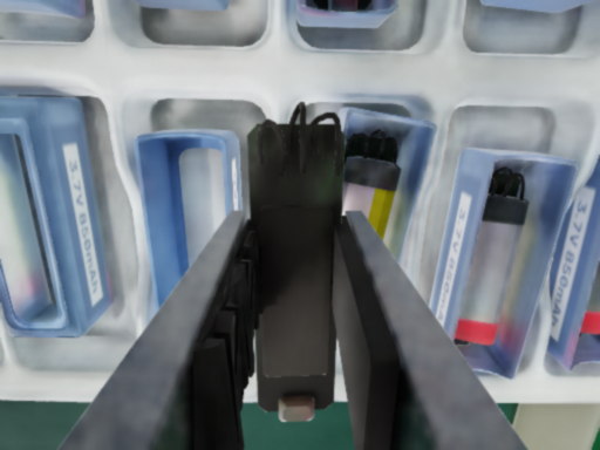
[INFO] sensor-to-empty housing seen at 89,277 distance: 13 centimeters
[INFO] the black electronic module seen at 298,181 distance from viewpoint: 7 centimeters
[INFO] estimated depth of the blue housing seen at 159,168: 12 centimeters
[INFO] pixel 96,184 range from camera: 13 centimeters
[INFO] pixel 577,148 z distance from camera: 12 centimeters
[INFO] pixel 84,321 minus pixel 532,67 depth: 2 centimeters
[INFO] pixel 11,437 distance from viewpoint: 17 centimeters
